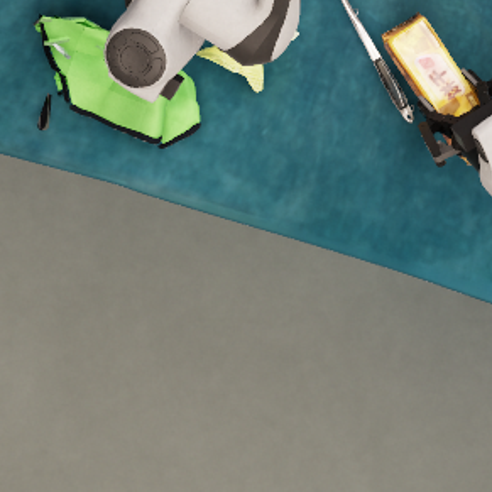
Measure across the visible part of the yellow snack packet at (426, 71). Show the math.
True size ~ 6.1 cm
Opposite edges: (409, 83), (451, 55)
Size in pixels = sqrt((451 - 409)**2 + (83 - 55)**2) = 50 px
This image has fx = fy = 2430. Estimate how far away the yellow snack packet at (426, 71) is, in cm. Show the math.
Depth = focal length * true size / size in pixels = 2430 * 6.1 / 50 = 296.5 cm
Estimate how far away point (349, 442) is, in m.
3.689
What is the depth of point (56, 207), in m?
3.695
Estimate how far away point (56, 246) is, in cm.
368.8
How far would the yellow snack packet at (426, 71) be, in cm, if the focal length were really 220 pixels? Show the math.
Depth = focal length * true size / size in pixels = 220 * 6.1 / 50 = 26.8 cm
